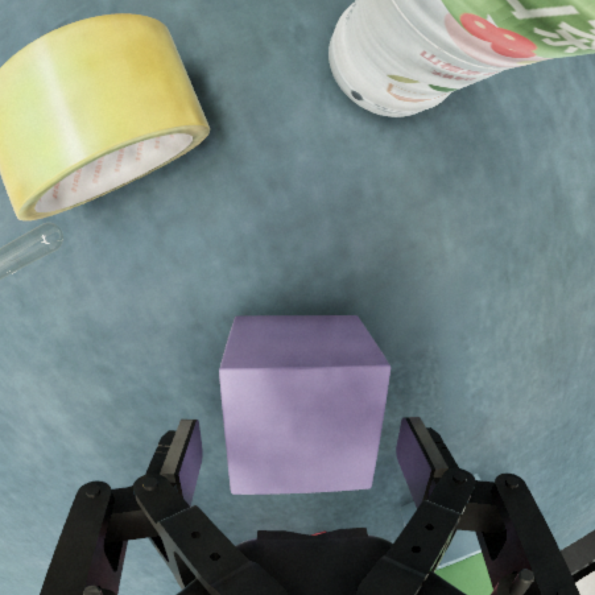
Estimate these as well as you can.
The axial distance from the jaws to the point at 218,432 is 69 millimetres.
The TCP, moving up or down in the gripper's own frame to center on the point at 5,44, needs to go 212 millimetres up.
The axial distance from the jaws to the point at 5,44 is 62 millimetres.
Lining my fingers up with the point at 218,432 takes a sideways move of 49 millimetres left.
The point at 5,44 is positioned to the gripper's left.
